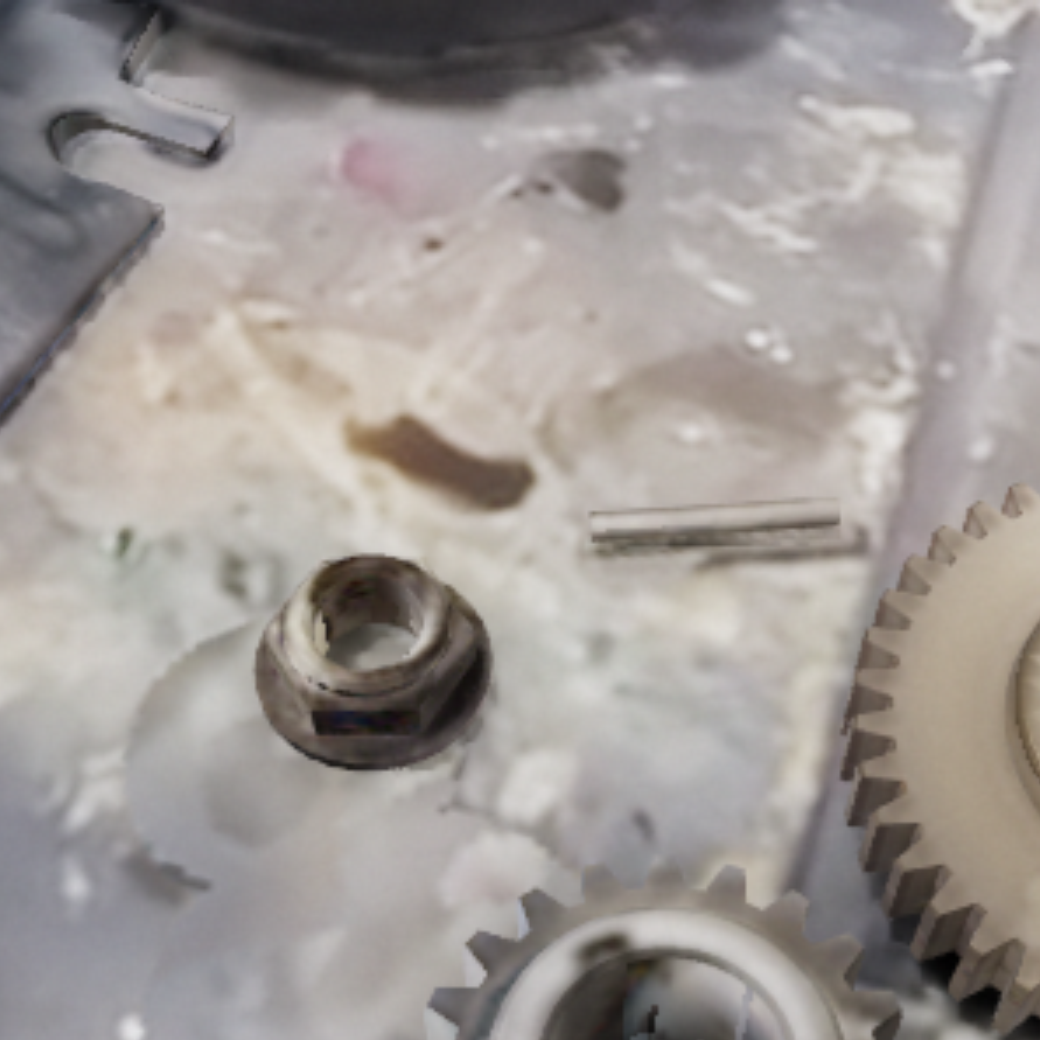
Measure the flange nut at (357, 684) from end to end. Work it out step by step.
Physical size ≈ 2.0 cm
Endpoints: (298, 750), (449, 584)
Size in the image = √((449 − 298)² + (750 − 584)²) = 224 px
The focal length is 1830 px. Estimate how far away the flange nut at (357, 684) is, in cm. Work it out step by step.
Depth = focal length × physical size / size in the image = 1830 × 2.0 / 224 = 16.3 cm
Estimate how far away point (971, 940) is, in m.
0.15
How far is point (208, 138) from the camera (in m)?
0.20
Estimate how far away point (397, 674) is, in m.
0.16
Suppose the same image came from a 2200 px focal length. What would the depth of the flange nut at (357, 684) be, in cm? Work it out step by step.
Depth = focal length × physical size / size in the image = 2200 × 2.0 / 224 = 19.6 cm
